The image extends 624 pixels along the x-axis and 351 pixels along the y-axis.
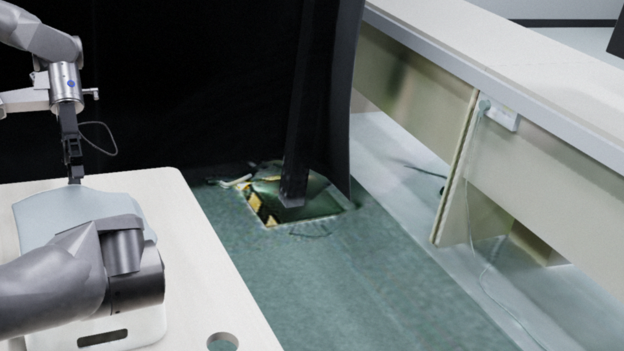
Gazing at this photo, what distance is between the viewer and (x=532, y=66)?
2101 millimetres

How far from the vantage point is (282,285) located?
6.721 feet

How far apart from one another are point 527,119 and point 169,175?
1.151 meters

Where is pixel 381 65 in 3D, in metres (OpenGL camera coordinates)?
(0.295, 0.467, -2.596)

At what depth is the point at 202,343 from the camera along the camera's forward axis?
3.078 feet

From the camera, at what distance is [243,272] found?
2.082 meters

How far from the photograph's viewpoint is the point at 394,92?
2536mm

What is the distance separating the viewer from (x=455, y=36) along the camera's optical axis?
2.304 metres

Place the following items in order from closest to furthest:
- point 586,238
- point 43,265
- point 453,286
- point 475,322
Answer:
1. point 43,265
2. point 586,238
3. point 475,322
4. point 453,286

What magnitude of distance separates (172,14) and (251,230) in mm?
824

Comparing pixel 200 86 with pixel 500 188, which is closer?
pixel 500 188

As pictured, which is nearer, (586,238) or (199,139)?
(586,238)

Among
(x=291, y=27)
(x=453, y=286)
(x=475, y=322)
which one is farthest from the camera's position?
(x=291, y=27)

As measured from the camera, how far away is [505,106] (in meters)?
1.962

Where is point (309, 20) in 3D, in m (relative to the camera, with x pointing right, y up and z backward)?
(-0.008, 0.531, -2.101)

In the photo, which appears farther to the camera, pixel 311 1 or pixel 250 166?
pixel 250 166

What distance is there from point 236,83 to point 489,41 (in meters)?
0.970

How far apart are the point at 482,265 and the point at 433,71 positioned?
751 millimetres

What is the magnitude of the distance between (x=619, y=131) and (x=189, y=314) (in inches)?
50.58

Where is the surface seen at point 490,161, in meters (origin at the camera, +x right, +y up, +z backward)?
(0.605, 0.046, -2.084)

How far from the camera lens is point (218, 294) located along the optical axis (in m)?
1.040

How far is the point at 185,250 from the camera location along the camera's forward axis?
1.131 m

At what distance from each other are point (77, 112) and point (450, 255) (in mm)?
1633
